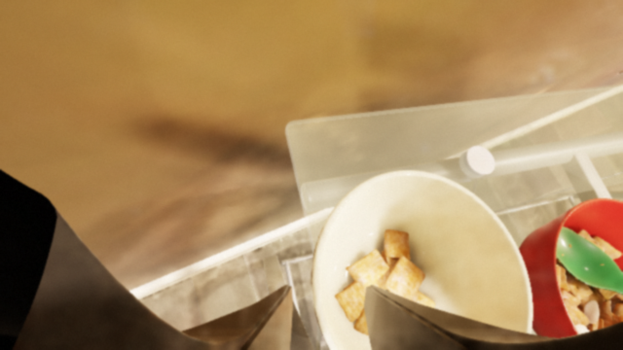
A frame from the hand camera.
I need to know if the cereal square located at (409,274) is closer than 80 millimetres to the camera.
no
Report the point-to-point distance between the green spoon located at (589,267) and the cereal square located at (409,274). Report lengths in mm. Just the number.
142
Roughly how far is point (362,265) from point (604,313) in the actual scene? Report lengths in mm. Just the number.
176
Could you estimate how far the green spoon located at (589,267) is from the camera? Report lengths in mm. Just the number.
225
